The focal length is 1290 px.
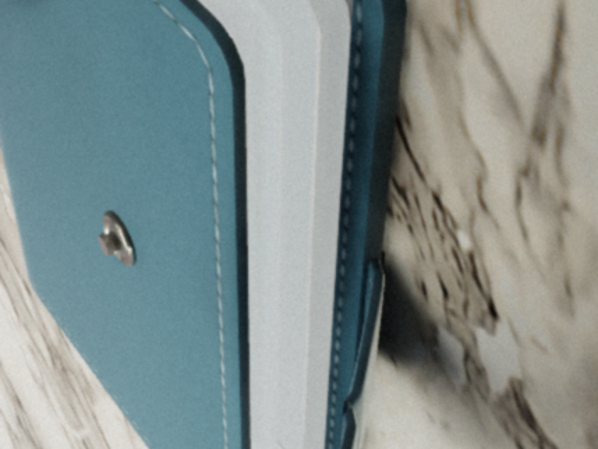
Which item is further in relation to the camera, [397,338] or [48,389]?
[48,389]

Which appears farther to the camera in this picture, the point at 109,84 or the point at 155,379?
the point at 155,379

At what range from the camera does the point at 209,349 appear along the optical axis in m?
0.167

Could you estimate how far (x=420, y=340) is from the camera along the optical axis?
0.166 metres

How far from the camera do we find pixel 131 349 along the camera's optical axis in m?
0.199

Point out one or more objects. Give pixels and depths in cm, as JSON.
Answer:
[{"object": "blue card holder", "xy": [188, 169], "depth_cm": 14.6}]

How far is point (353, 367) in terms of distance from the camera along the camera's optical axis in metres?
0.178

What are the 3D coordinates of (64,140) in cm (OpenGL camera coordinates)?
(-3.3, 1.2, -18.3)

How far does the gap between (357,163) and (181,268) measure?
0.027m

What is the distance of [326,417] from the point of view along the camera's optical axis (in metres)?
0.194

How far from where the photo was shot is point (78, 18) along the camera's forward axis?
0.514ft

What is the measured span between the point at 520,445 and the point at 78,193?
74 mm

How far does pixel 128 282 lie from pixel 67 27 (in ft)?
0.134

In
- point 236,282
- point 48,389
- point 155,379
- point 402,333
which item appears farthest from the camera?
point 48,389

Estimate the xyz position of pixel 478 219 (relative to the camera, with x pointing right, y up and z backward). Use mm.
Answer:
(20, 1, -142)

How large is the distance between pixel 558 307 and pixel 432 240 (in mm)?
21

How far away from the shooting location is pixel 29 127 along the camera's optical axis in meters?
0.195

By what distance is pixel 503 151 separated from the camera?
133 mm
